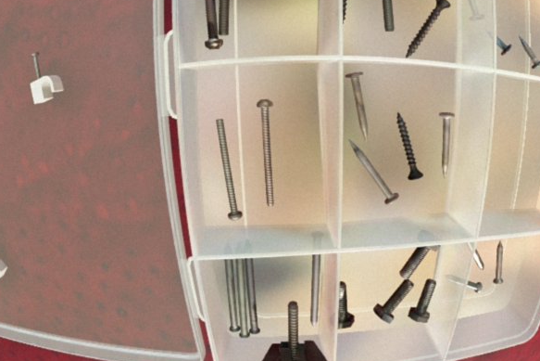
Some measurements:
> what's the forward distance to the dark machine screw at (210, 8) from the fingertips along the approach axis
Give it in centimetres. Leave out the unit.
4.3
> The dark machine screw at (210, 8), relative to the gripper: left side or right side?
left
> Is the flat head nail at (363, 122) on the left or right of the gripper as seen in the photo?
right
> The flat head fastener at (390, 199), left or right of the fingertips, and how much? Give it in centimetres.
3.7 to the right
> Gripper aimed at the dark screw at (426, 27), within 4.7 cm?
no
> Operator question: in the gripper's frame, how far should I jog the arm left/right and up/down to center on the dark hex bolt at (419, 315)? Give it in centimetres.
5.6 to the right, 2.1 down
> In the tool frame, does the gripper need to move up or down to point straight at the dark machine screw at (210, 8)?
up
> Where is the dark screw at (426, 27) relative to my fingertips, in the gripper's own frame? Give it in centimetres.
4.8 to the right, 9.6 up, 4.8 forward
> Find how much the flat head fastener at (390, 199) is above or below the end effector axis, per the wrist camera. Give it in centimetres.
3.2 up
